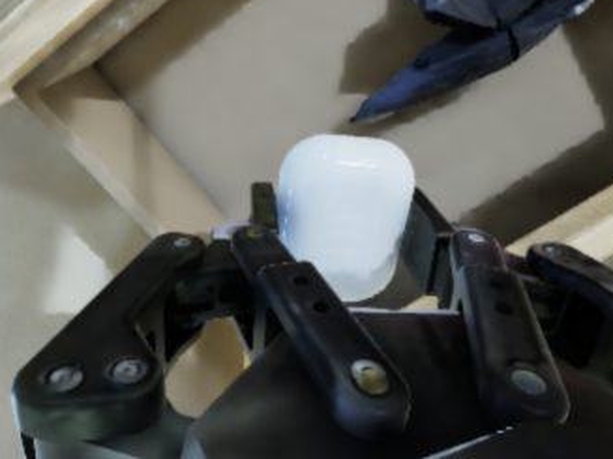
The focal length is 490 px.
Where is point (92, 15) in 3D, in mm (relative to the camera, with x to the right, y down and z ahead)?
(-98, -98, 209)

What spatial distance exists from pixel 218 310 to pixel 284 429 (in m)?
0.06

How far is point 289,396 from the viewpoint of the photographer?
0.272ft

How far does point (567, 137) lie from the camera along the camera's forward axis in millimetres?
361

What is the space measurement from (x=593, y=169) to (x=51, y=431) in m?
0.40

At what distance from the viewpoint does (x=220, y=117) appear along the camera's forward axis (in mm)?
323

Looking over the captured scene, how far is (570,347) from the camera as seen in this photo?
136 millimetres

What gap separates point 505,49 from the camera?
0.876 ft

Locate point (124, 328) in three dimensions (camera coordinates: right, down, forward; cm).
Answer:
(-3.4, 1.8, 8.9)

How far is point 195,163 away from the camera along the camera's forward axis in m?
0.34

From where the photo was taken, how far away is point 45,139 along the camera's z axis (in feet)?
1.52

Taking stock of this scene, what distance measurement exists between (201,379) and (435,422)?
1.434ft

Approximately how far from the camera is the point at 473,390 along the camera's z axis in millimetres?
88

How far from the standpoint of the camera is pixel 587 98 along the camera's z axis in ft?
1.15

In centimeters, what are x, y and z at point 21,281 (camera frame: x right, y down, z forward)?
(-20.8, 3.6, 34.2)
